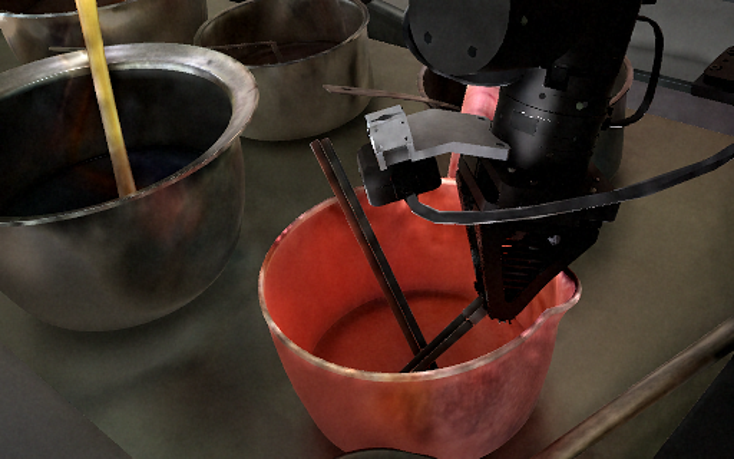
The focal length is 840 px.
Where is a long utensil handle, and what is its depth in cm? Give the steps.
Location: (598, 425)
Opposite edges: (631, 385), (647, 409)
Size in pixels = sqrt((647 - 631)**2 + (409 - 385)**2) = 29 px
Actual size ~ 1.7 cm
Depth = focal length * actual size / size in pixels = 840 * 1.7 / 29 = 49.2 cm
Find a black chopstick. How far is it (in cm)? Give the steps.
Location: (383, 283)
Opposite edges: (314, 141), (418, 353)
Size in pixels = sqrt((418 - 314)**2 + (353 - 141)**2) = 236 px
Actual size ~ 16.0 cm
Depth = focal length * actual size / size in pixels = 840 * 16.0 / 236 = 56.9 cm
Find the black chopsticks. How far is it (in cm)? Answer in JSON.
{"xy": [419, 337], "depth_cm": 53.1}
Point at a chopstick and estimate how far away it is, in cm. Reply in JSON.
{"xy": [442, 339], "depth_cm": 51.7}
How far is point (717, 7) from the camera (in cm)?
150.2
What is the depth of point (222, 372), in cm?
59.6
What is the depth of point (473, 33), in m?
0.360
